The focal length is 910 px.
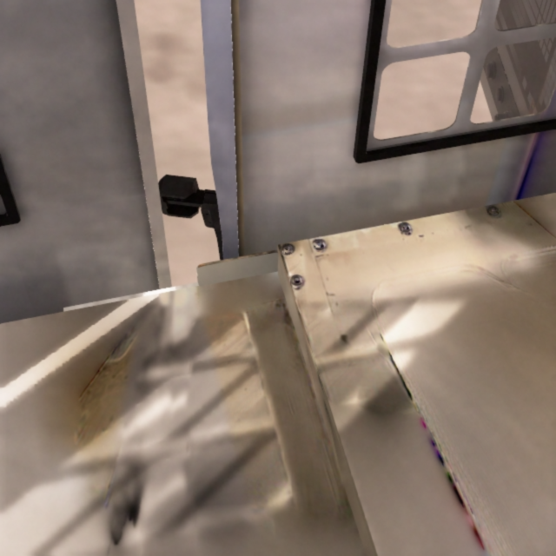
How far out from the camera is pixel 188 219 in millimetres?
2531

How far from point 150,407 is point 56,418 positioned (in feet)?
0.263

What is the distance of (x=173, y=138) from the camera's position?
2717 millimetres

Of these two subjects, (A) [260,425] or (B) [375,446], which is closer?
(B) [375,446]

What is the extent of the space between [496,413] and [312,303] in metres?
0.181

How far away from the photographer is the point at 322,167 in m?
0.834

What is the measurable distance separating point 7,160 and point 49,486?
10.45 inches

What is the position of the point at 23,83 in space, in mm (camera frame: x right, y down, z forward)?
(-190, -144, 678)

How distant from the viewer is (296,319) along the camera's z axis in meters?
0.814

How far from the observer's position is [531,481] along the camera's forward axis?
70.1 cm

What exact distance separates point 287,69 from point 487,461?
1.142 feet

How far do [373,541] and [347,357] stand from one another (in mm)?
159

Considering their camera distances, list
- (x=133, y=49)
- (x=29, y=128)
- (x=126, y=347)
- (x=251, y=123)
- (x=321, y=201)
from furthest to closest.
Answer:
(x=321, y=201) > (x=126, y=347) > (x=251, y=123) > (x=29, y=128) > (x=133, y=49)

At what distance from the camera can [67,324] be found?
2.727 ft

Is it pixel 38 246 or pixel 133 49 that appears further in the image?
pixel 38 246

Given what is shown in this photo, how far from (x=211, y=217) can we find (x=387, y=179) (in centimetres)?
20.5

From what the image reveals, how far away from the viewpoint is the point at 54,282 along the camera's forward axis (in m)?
0.870

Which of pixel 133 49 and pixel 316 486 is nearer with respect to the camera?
pixel 133 49

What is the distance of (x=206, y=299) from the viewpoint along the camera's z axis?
85.0 cm

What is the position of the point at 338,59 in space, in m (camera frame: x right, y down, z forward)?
(0.049, -0.176, 0.735)

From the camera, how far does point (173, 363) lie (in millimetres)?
808

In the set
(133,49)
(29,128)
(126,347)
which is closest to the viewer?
(133,49)

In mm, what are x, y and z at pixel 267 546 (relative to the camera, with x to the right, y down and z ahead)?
(-8, 209, 711)
